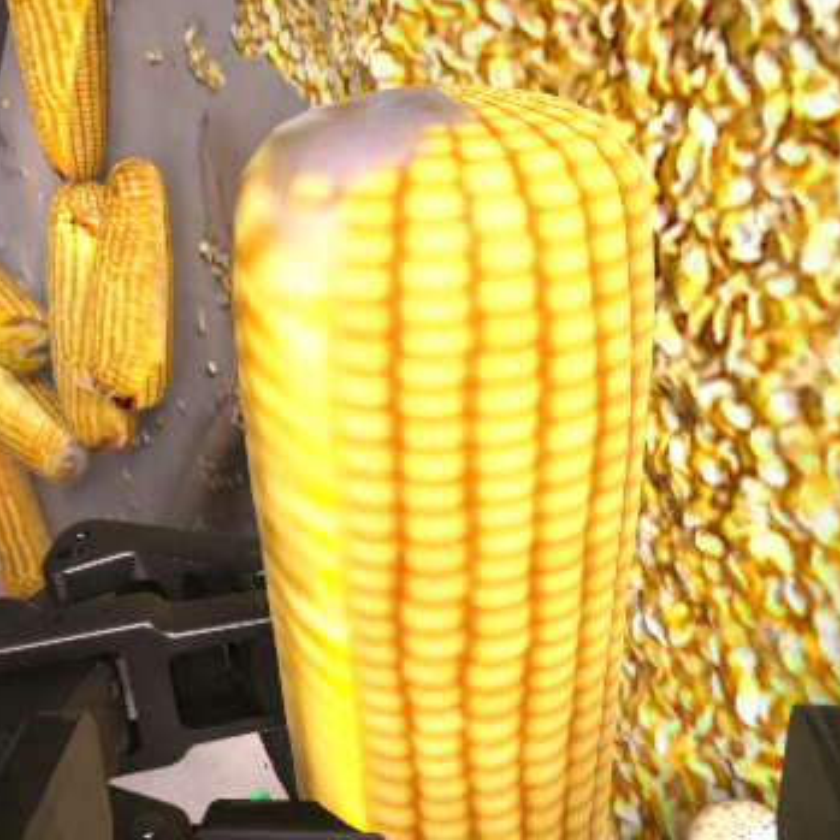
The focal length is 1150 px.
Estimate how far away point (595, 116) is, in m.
0.151
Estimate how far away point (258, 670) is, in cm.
23.0
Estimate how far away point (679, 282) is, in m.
0.328
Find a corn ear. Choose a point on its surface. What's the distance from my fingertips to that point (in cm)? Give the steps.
Where the fingertips would meet: pixel (445, 716), depth ≈ 13.9 cm
Corn ear: pixel (379, 297), depth ≈ 13.3 cm
Ahead = object depth - fingertip depth = 13.3 - 13.9 = -0.6 cm
Right of the fingertips ≈ -0.8 cm
Down from the fingertips ≈ -5.0 cm
Distance = √(ahead² + right² + down²) = √((-0.6)² + (-0.8)² + (-5.0)²) = 5.1 cm
